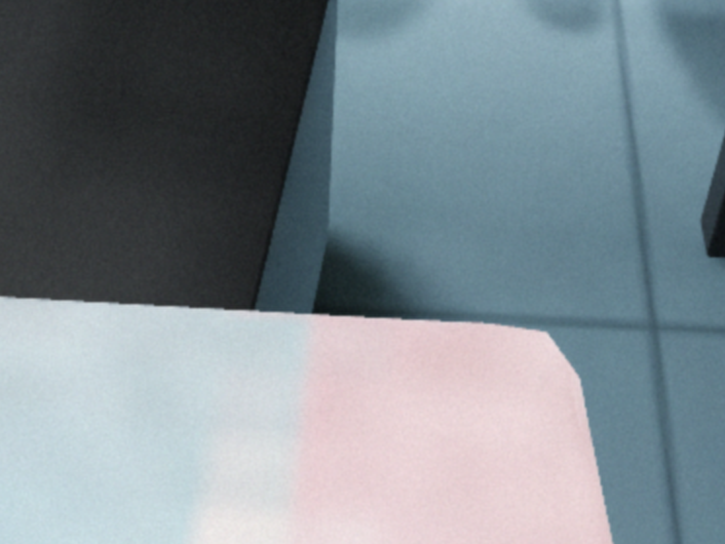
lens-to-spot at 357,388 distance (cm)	20
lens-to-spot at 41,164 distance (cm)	72
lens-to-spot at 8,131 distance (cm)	73
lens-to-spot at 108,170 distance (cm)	72
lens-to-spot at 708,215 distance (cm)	103
